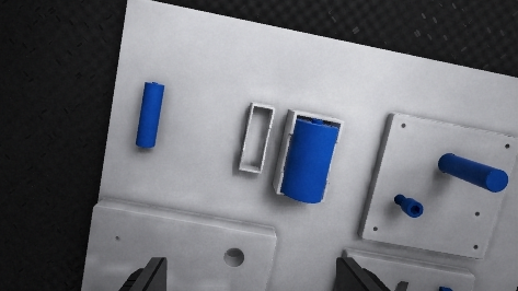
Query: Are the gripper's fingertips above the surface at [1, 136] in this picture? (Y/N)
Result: N.
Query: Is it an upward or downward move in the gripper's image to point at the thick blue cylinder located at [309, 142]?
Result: up
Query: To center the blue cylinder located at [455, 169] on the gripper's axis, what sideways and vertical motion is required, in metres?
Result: right 0.160; up 0.044
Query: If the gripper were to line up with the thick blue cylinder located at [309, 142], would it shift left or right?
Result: right
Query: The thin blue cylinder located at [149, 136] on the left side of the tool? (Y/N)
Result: Y.
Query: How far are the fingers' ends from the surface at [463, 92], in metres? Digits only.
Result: 0.224
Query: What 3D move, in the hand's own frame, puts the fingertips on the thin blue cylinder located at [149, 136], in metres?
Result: left 0.075; up 0.069; forward 0.064
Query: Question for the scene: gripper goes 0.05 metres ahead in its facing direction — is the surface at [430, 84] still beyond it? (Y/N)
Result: Y.
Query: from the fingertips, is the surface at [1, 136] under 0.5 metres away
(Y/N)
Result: Y.
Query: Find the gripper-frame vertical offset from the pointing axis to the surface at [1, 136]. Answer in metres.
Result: up 0.069
